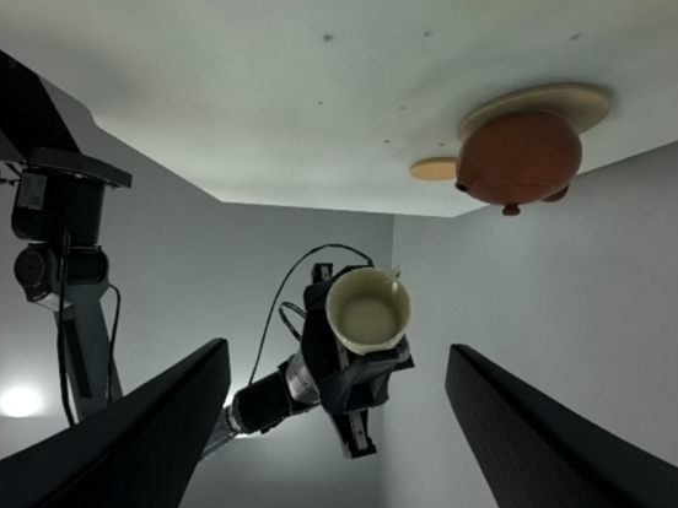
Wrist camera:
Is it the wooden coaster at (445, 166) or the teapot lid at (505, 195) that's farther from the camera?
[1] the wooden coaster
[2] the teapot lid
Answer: 1
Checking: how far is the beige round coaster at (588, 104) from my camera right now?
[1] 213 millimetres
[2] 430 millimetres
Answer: 1
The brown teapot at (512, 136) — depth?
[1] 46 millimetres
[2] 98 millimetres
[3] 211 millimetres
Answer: 3
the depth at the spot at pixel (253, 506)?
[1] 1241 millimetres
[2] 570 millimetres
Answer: 1
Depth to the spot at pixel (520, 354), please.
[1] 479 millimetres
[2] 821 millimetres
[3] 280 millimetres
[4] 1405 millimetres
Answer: 1
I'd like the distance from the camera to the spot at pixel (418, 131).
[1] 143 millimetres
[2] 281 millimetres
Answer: 2
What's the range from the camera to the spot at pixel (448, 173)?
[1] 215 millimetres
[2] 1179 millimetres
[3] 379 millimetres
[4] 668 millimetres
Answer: 3
